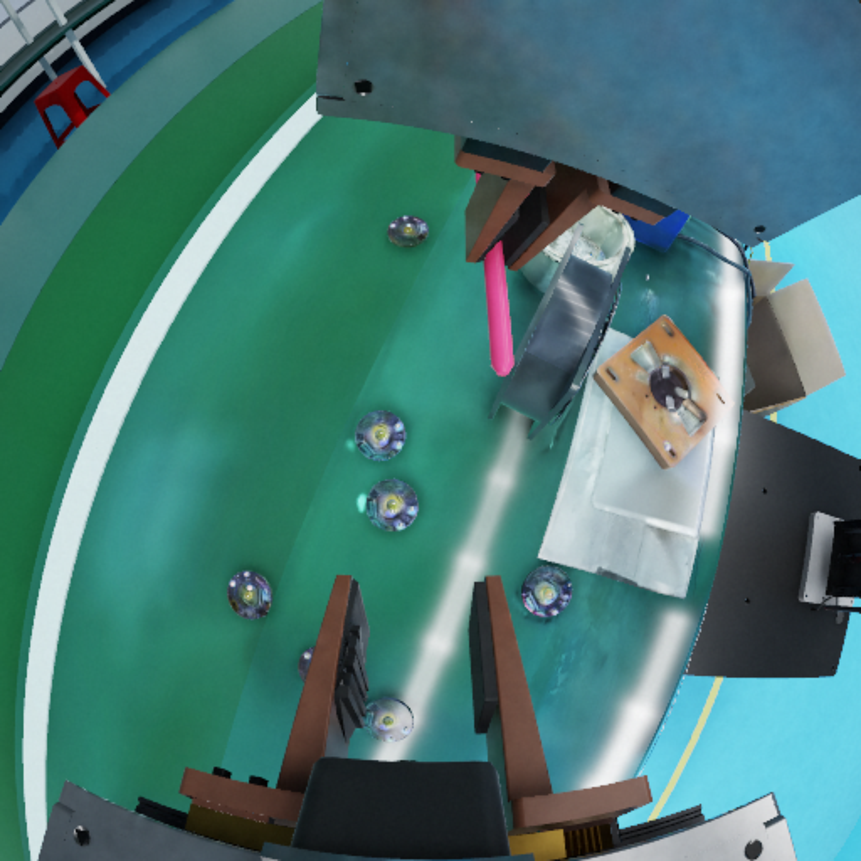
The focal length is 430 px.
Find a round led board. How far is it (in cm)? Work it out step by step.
Position in the image: (380, 429)
Edges: (355, 435), (405, 435)
Span in the image = 405 - 355 = 50 px
Physical span ~ 4.0 cm
Depth = focal length * physical span / span in the image = 430 * 4.0 / 50 = 34.4 cm
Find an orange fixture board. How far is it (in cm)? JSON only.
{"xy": [658, 359], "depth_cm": 33.8}
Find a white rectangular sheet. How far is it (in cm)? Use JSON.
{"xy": [636, 528], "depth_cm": 31.4}
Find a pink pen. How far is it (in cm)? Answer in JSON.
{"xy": [498, 293], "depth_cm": 15.3}
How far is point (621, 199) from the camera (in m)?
0.10
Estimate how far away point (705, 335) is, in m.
0.36
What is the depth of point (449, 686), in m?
0.29
